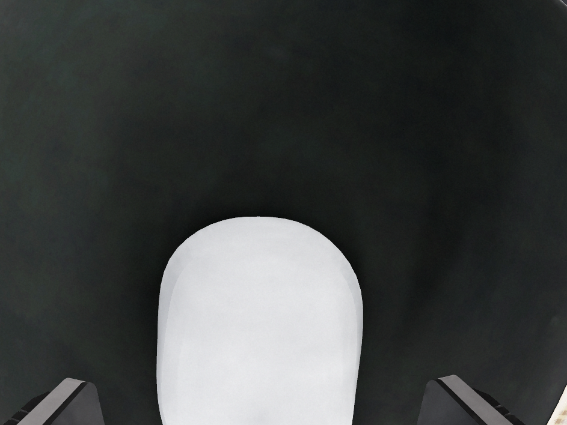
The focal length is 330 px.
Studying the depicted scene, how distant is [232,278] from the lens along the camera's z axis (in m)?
0.075

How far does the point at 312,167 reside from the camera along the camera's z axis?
106 millimetres

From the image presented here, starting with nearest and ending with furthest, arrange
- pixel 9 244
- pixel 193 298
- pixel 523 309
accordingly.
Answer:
pixel 193 298, pixel 9 244, pixel 523 309

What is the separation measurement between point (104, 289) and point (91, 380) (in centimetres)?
4.1

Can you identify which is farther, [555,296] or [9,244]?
[555,296]

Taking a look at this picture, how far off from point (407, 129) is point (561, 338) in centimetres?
13.9

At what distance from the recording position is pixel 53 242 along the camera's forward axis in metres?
0.099

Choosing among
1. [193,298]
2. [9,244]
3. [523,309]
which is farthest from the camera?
[523,309]

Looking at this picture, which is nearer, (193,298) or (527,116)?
(193,298)

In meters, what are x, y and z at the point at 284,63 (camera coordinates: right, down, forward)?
(0.001, -0.049, 0.103)

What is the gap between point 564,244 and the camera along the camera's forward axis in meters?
0.119

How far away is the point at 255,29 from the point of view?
0.102 meters

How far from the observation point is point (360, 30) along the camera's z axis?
0.105 m

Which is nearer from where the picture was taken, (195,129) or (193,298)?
(193,298)

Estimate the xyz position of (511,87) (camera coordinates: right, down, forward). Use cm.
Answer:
(9.9, -5.0, 11.2)

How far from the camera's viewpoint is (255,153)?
104mm

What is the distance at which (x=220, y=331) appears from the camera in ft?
0.241

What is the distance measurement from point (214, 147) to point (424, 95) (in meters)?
0.076

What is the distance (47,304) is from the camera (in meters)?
0.099

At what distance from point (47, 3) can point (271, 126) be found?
11.0 centimetres

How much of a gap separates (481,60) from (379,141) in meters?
0.062

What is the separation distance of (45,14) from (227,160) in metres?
0.101

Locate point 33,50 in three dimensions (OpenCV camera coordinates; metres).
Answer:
(-0.098, -0.063, 0.094)
